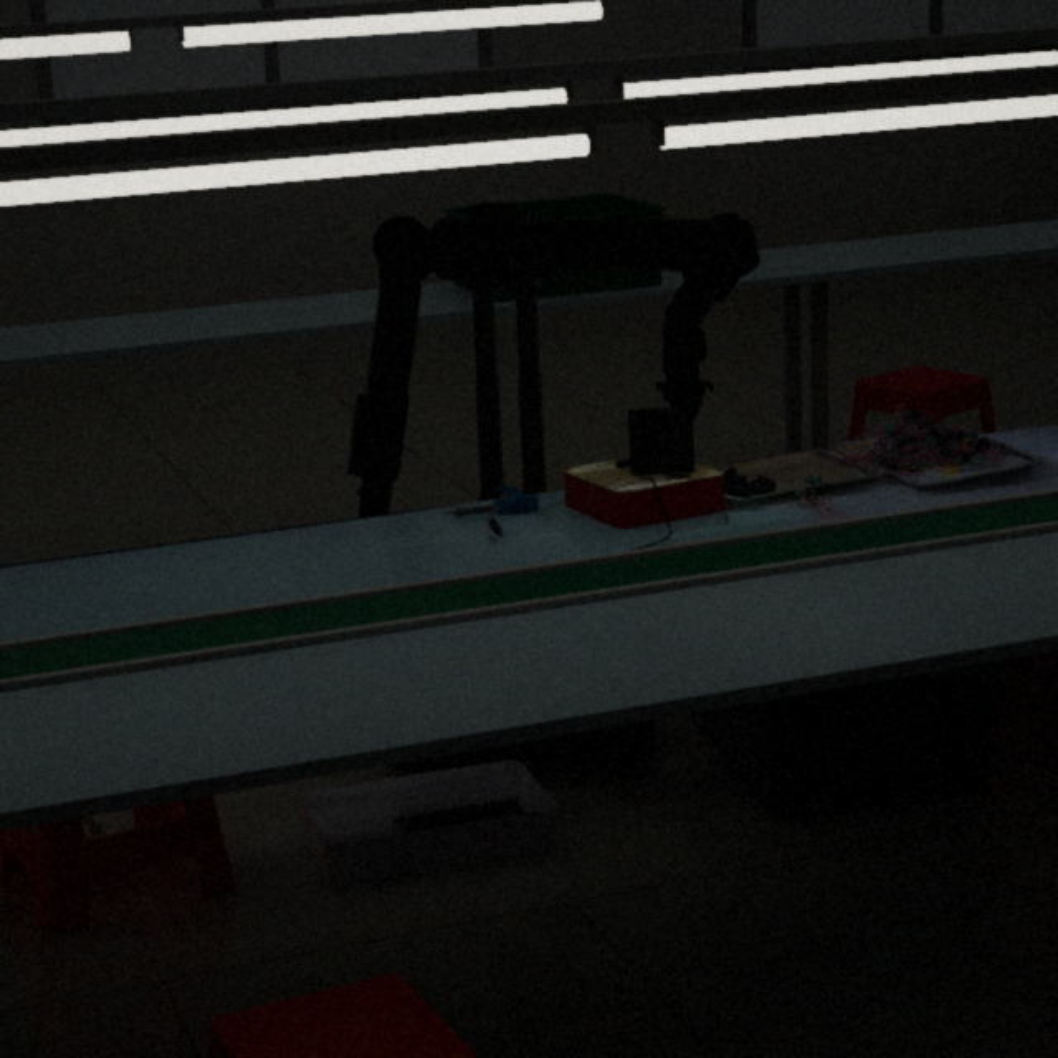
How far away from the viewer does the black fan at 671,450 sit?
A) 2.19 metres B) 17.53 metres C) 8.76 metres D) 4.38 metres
D

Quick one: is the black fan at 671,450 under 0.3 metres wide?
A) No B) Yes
B

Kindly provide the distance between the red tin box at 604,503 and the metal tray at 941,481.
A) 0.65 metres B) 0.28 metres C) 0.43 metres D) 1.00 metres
A

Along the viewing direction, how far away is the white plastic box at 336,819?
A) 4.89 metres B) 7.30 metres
A

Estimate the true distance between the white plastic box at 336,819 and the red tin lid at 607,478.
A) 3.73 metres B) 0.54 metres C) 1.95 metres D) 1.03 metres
D

